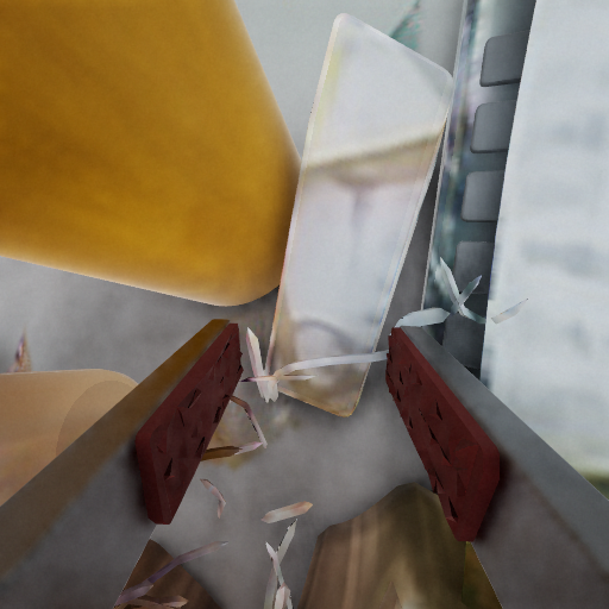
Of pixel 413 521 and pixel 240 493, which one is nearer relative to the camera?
pixel 413 521

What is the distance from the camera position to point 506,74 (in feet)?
0.248

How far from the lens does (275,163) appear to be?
6.7 centimetres

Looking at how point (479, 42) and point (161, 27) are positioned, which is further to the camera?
point (479, 42)

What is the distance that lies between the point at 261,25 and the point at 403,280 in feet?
0.524

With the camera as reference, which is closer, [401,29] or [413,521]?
[413,521]

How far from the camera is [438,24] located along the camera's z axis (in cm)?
10.5

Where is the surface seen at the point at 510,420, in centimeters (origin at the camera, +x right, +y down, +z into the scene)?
(2.8, 1.6, 3.6)

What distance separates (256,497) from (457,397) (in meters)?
0.088

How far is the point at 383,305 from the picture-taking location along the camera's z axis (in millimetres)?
73

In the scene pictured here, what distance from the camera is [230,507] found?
0.316ft

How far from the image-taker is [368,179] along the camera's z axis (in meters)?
0.066

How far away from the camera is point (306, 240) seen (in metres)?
0.070

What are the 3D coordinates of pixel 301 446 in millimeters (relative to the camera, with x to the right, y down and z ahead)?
(-1, 51, 92)

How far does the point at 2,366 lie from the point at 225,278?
0.181 meters

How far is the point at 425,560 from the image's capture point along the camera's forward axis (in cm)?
5.8

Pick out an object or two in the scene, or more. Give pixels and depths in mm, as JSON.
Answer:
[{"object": "white packet", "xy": [380, 144], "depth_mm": 64}]

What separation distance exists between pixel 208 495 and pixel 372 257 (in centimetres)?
10.7
